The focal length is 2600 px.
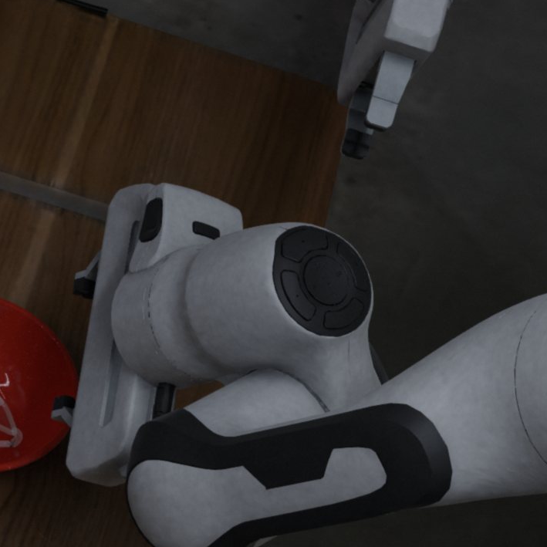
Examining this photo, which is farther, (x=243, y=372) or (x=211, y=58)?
(x=211, y=58)

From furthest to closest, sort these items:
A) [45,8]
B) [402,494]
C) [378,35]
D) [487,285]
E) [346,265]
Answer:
[487,285] > [45,8] > [378,35] > [346,265] > [402,494]

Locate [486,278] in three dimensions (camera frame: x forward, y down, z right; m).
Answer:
(2.397, 0.004, 0.196)

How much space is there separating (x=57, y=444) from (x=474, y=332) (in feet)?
1.699

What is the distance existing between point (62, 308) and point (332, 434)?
60.6 cm

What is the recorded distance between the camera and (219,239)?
5.268 feet

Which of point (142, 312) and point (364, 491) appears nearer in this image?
point (364, 491)

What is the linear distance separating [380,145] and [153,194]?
0.633 m

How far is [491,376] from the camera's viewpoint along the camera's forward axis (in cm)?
139.8

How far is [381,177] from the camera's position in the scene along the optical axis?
2.327 meters

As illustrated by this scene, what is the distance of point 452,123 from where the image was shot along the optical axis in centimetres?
226.4

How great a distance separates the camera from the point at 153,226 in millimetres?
1679

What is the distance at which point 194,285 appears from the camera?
1.591 metres

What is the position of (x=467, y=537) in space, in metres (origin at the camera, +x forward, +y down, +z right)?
(2.681, 0.272, 0.200)

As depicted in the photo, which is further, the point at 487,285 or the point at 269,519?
the point at 487,285

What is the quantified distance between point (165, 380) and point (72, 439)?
92mm

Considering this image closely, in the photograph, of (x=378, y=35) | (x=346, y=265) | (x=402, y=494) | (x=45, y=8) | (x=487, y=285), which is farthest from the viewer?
(x=487, y=285)

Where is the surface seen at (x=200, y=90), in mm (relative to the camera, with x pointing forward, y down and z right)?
(2206, -155, -62)

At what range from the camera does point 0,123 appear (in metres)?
2.120

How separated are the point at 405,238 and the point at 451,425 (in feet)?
3.200

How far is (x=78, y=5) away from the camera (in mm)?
2230

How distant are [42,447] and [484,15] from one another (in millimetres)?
569

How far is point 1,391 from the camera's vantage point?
194.2 cm
